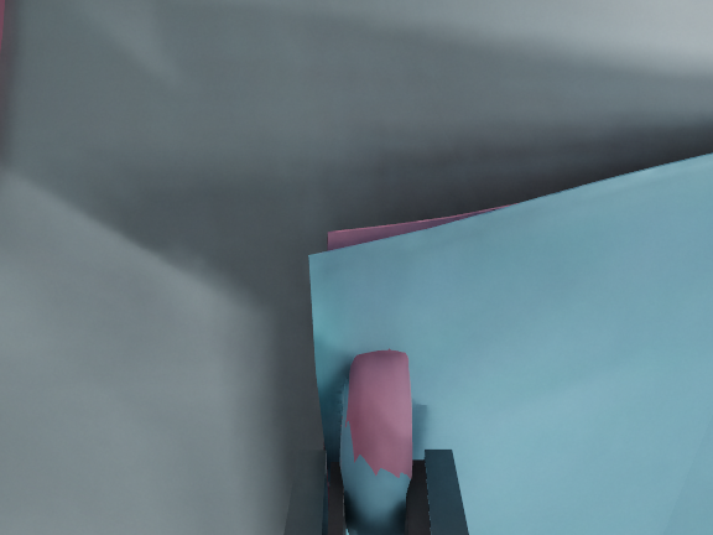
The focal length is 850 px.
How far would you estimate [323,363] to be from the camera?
11.6 cm

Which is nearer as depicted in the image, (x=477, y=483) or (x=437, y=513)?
(x=437, y=513)

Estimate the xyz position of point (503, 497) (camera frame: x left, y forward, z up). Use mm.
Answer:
(-28, 160, -44)

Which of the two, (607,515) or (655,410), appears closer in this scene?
(655,410)

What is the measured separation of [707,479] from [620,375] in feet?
0.177

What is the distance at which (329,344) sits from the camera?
0.375 ft

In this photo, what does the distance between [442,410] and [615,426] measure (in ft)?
0.147

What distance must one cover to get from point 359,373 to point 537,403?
42 millimetres

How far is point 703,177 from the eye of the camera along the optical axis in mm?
119

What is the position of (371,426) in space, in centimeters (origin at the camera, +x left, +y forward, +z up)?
(-0.2, 11.4, -2.1)

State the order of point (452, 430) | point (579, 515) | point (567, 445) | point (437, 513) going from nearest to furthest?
1. point (437, 513)
2. point (452, 430)
3. point (567, 445)
4. point (579, 515)

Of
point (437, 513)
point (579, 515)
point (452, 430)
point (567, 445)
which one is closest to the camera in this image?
point (437, 513)

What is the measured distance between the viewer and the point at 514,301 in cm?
12.2

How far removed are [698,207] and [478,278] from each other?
0.036 metres

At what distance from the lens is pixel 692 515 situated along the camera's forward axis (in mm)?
192

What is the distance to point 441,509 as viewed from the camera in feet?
0.379

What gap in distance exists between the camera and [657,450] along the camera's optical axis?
6.64 inches

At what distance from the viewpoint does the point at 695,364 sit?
0.152 meters

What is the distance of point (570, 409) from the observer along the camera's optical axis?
0.148 meters

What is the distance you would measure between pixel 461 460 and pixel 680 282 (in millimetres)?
46

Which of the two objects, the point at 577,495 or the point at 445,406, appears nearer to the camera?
the point at 445,406

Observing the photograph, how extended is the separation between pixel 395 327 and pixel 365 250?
14 mm

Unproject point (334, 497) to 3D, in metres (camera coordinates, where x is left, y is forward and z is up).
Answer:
(0.003, 0.117, -0.032)
